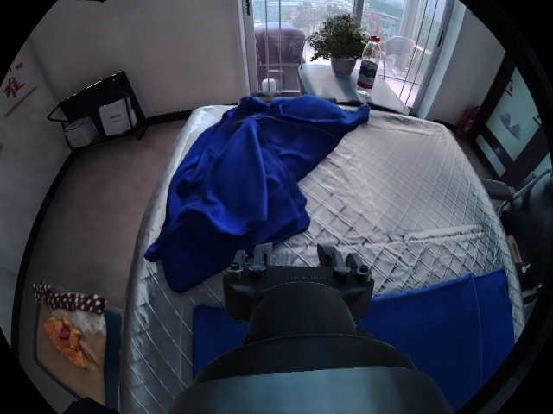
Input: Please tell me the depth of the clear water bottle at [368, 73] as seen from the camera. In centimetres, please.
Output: 55.7
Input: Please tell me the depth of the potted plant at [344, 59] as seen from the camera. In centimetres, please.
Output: 66.5
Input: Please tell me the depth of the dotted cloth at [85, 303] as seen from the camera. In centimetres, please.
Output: 56.2
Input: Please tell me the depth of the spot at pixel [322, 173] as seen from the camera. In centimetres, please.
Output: 42.8
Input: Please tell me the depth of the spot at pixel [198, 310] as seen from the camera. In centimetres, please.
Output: 27.7
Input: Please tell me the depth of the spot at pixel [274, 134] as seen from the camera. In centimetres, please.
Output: 41.2
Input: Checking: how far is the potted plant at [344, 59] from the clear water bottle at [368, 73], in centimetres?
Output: 18.5
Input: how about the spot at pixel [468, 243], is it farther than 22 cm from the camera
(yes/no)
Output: Yes.
